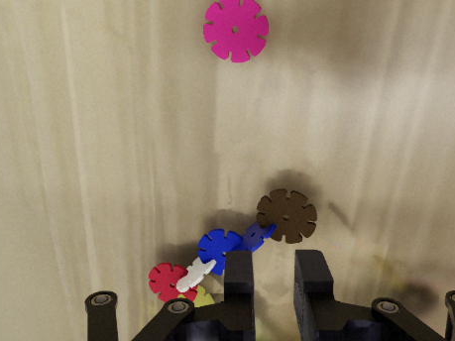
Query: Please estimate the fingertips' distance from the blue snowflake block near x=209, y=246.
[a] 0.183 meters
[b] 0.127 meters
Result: b
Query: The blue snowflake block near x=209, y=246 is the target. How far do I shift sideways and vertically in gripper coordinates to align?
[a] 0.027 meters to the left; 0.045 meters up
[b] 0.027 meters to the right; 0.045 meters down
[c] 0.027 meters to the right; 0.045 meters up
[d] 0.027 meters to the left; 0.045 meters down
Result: d
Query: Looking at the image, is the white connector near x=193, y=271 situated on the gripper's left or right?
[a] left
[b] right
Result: a
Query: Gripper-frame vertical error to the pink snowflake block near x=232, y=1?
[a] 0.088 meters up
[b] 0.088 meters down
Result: a
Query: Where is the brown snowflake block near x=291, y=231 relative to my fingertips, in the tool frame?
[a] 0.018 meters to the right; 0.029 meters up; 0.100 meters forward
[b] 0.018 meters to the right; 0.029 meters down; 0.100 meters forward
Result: b
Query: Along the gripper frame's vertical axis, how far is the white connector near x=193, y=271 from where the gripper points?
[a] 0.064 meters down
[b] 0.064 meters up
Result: a
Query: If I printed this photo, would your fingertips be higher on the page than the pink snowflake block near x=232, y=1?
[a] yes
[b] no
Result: b
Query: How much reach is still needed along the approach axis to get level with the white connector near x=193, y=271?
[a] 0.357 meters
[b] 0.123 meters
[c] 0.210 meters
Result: b
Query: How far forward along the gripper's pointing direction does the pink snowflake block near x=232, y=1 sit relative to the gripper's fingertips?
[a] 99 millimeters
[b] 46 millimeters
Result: a
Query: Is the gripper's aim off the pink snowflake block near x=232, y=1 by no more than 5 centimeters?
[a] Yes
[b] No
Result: b
